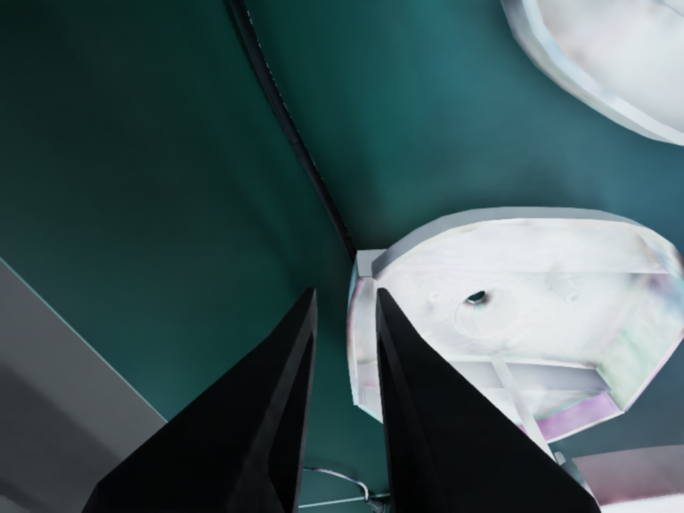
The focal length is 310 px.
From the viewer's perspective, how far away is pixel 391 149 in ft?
0.356

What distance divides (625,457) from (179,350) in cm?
21.9

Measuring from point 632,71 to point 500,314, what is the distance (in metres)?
0.090

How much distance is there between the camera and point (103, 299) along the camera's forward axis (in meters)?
0.146

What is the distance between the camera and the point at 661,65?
72mm

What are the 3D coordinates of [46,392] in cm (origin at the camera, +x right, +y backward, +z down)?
(-128.4, -136.2, 59.1)

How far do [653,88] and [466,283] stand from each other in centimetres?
7.1

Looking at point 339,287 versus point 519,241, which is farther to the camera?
point 339,287

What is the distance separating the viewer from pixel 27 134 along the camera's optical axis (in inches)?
4.36

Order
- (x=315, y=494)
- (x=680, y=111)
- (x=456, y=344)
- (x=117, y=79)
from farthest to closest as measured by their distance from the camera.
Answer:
(x=315, y=494)
(x=456, y=344)
(x=117, y=79)
(x=680, y=111)

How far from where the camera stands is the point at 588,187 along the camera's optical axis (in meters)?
0.112

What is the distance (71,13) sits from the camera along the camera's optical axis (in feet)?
0.305

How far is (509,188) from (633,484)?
0.464ft

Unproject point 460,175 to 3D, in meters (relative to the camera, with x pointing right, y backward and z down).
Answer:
(0.042, -0.112, -0.029)

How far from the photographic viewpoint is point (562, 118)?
10.2cm

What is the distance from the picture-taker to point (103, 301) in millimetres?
146
